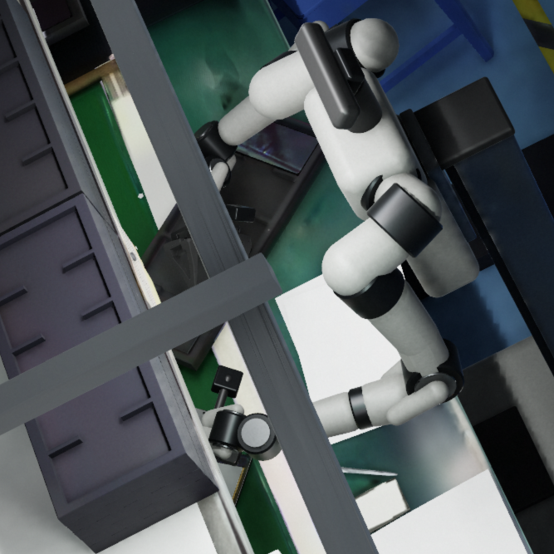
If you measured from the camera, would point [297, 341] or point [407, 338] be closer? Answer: point [407, 338]
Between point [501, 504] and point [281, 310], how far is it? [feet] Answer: 1.8 ft
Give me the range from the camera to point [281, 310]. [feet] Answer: 13.4 ft
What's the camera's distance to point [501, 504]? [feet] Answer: 12.3 ft
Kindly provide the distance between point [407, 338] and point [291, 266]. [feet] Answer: 2.2 ft
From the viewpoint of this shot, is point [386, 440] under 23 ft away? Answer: yes
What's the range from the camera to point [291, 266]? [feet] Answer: 13.5 ft
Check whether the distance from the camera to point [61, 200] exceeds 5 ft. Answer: yes
